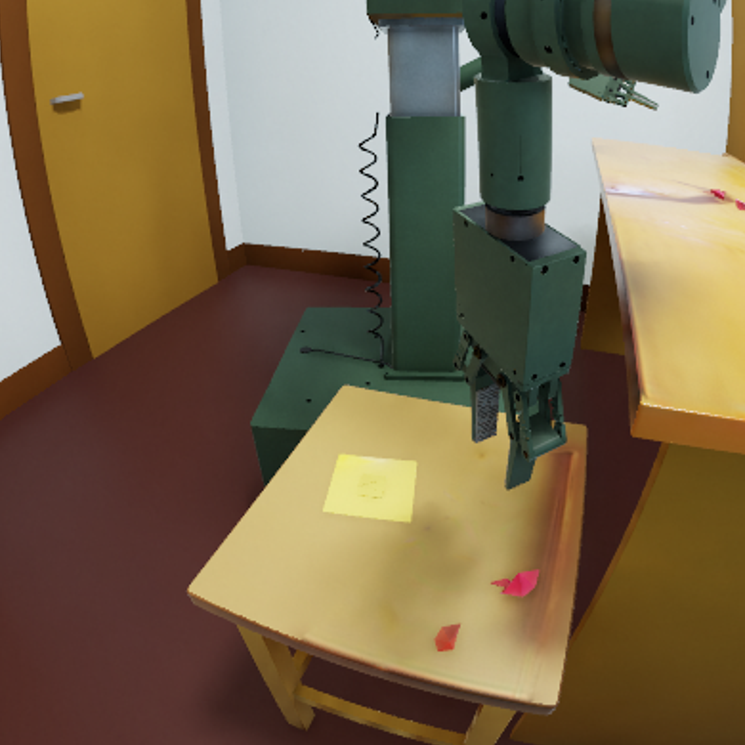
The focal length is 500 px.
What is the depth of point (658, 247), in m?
0.479
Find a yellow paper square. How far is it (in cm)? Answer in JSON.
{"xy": [340, 503], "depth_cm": 54.7}
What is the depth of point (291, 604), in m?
0.426
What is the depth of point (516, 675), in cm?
34.1
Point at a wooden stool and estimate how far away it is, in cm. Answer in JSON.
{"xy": [329, 606], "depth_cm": 42.4}
